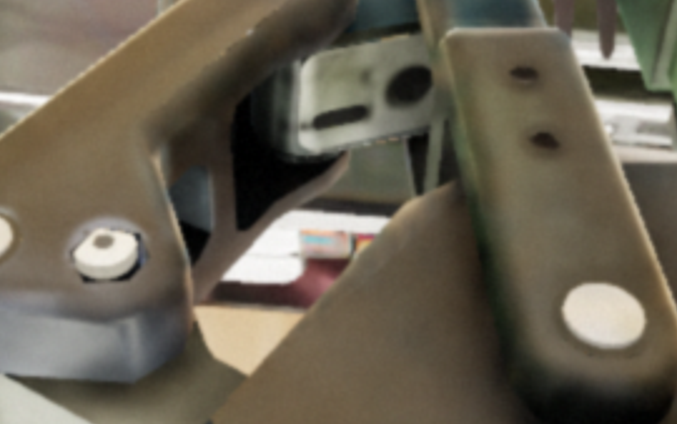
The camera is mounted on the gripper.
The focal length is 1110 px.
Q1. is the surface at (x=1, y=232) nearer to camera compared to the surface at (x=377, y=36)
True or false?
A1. True

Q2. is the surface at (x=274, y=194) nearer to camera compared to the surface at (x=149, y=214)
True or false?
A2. False

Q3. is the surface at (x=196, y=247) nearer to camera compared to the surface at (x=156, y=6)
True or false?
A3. True

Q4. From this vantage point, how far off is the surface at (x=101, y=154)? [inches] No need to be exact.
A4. I'd estimate 4 inches.

